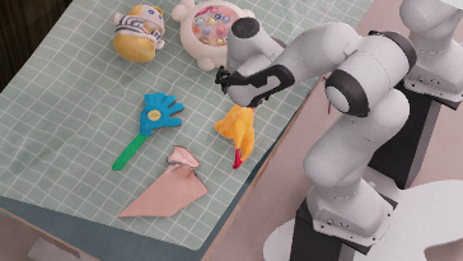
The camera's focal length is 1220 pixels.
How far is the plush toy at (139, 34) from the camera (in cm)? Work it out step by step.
Actual size ≈ 16.2 cm
Opposite edges: (139, 5), (139, 62)
Apparent size = 62 − 5 = 57 px
Depth = focal length × actual size ÷ apparent size = 1220 × 16.2 ÷ 57 = 346.7 cm
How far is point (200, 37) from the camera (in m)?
3.420
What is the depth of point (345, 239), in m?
3.140
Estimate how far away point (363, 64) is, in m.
2.562
